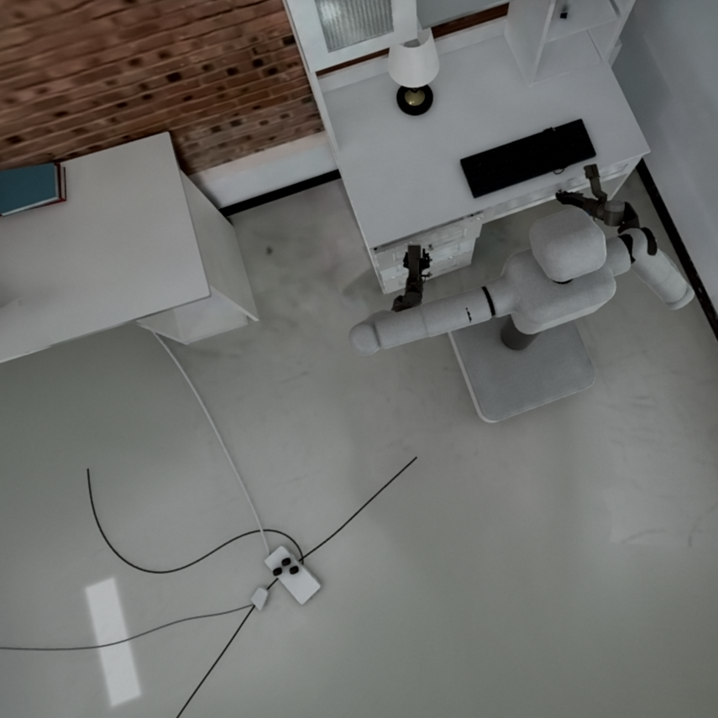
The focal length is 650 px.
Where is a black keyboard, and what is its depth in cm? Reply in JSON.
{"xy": [576, 139], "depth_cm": 219.2}
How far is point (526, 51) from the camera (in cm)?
216.3
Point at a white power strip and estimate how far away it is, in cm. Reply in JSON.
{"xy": [306, 585], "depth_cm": 256.8}
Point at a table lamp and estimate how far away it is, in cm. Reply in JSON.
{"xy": [413, 75], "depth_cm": 199.0}
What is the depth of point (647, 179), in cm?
293.0
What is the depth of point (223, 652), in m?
2.54
